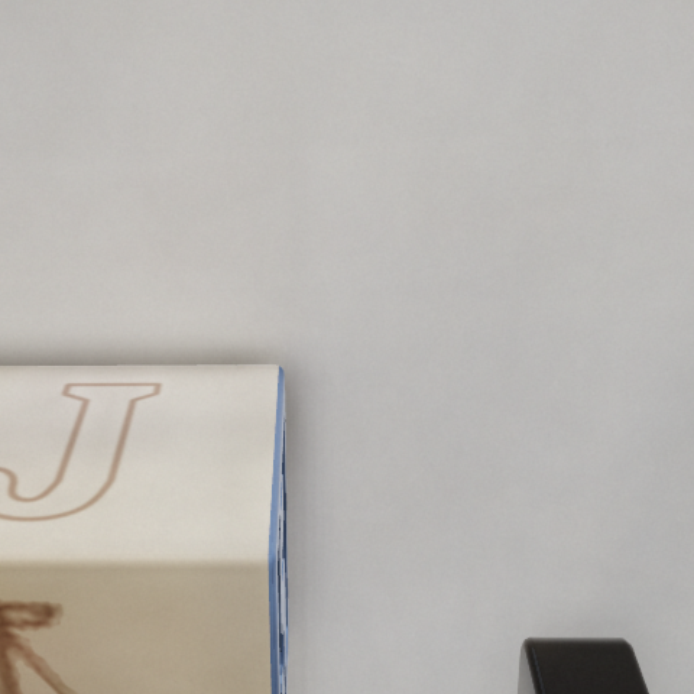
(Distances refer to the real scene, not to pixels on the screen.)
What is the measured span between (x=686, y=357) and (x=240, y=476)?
1.72 inches

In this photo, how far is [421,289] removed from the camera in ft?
0.363

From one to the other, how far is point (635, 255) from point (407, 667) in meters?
0.048

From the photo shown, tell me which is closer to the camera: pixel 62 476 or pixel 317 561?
pixel 62 476

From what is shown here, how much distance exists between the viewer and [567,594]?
4.92 inches

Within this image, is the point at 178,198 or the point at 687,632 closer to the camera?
the point at 178,198

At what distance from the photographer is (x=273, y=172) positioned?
0.106 m

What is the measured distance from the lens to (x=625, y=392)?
0.116m

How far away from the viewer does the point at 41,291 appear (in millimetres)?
110

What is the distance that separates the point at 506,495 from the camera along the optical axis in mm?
120

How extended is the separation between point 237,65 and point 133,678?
1.90 inches

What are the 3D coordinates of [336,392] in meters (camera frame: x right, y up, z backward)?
(-0.001, -0.004, -0.115)

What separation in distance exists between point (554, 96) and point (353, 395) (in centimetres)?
3.2

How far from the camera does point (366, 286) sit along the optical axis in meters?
0.110

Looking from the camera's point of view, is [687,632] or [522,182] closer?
[522,182]

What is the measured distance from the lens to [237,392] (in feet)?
0.352

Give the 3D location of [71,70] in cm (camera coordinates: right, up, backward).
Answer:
(-2.2, 2.3, -10.2)

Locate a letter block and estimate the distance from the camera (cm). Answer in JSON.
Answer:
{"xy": [20, 609], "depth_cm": 8.8}
